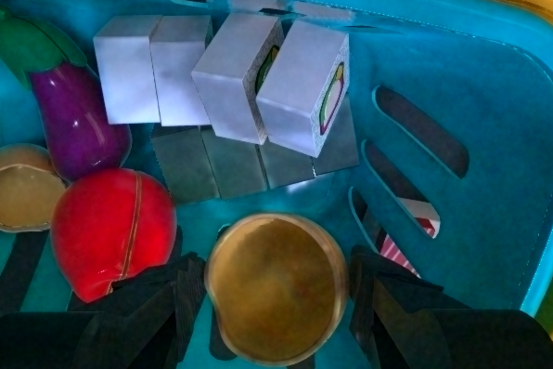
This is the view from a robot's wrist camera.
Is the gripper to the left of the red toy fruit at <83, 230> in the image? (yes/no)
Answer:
no
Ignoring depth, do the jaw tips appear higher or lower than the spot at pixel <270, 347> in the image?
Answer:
higher
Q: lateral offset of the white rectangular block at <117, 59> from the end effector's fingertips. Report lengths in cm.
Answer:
6.5 to the left
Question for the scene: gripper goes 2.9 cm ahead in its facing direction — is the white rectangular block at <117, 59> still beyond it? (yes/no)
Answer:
yes
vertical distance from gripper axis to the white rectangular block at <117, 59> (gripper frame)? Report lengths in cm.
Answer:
6.1 up
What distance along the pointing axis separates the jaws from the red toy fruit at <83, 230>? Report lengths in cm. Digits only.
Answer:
4.0
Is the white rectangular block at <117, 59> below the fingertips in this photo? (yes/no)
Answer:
no
